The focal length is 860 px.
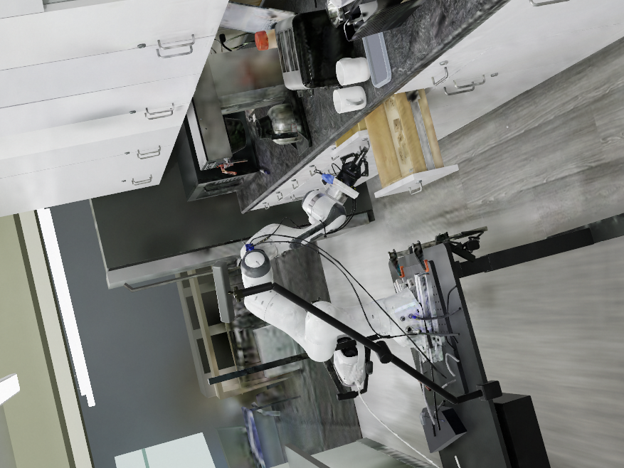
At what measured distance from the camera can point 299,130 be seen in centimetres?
349.2

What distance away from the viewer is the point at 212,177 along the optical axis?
14.810 ft

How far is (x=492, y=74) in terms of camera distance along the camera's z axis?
2761 mm

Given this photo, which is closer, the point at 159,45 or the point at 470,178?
the point at 159,45

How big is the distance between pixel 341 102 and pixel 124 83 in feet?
2.415

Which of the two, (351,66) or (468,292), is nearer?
(351,66)

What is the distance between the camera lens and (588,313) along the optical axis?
3.436 m

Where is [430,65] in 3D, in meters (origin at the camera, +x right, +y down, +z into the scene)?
(0.335, -0.476, 2.408)

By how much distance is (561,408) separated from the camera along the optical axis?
3821 mm

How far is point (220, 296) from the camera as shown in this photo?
2.266m

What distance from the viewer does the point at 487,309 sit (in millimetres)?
4323

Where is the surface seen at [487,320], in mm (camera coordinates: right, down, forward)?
(892, 439, 4352)

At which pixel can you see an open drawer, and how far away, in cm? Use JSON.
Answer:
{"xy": [419, 123], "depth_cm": 275.1}

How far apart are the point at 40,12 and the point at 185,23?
45.5cm

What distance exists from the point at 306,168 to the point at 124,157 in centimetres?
89.3

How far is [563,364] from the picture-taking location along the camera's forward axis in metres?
3.714

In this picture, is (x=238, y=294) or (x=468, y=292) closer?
(x=238, y=294)

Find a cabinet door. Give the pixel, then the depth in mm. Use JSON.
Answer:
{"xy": [6, 40], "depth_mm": 2209}

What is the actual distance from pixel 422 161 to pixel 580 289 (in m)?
1.113
